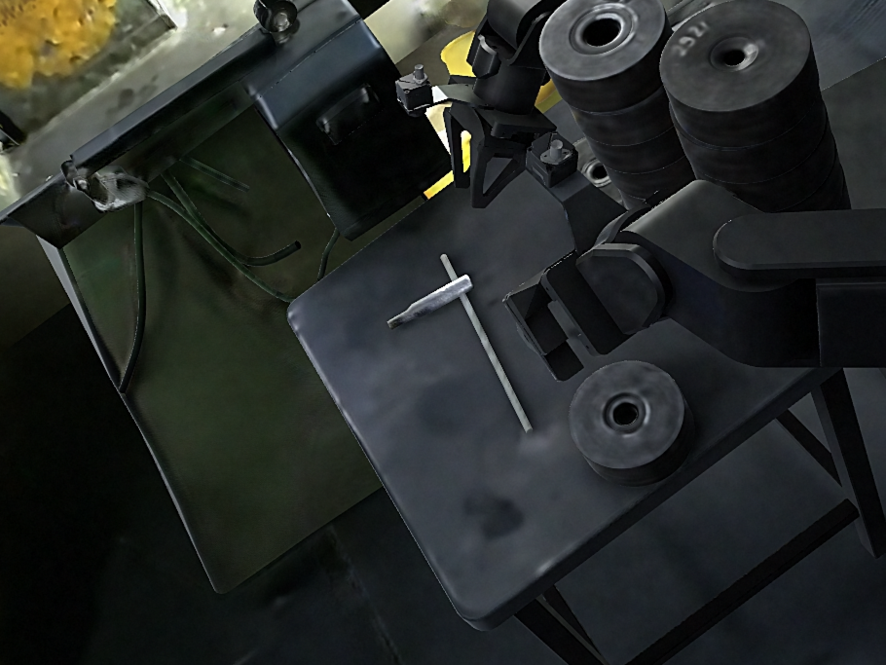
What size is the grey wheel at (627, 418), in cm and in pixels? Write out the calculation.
True size ≈ 10.5 cm
Endpoints: (601, 368), (661, 480)
Size in the image = √((661 − 601)² + (480 − 368)²) = 127 px
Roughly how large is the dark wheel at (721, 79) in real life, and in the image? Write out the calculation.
True size ≈ 9.2 cm
Endpoints: (668, 97), (812, 49)
Size in the image = √((812 − 668)² + (97 − 49)²) = 152 px
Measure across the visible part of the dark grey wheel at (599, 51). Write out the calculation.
True size ≈ 9.5 cm
Endpoints: (550, 76), (668, 19)
Size in the image = √((668 − 550)² + (76 − 19)²) = 131 px
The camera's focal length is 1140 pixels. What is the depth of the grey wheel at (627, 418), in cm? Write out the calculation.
Distance = focal length × true size / size in the image = 1140 × 10.5 / 127 = 94.3 cm
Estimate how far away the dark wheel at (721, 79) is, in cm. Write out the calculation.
Distance = focal length × true size / size in the image = 1140 × 9.2 / 152 = 69.0 cm
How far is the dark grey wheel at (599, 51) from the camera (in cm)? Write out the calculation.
Distance = focal length × true size / size in the image = 1140 × 9.5 / 131 = 82.7 cm
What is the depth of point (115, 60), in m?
1.226
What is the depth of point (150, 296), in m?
1.312
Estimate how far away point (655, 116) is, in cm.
86.4
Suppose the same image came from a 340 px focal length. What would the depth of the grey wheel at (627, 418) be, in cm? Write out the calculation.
Distance = focal length × true size / size in the image = 340 × 10.5 / 127 = 28.1 cm
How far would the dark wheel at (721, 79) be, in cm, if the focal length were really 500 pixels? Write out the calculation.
Distance = focal length × true size / size in the image = 500 × 9.2 / 152 = 30.3 cm
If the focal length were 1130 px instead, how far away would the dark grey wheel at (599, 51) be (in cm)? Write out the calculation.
Distance = focal length × true size / size in the image = 1130 × 9.5 / 131 = 81.9 cm
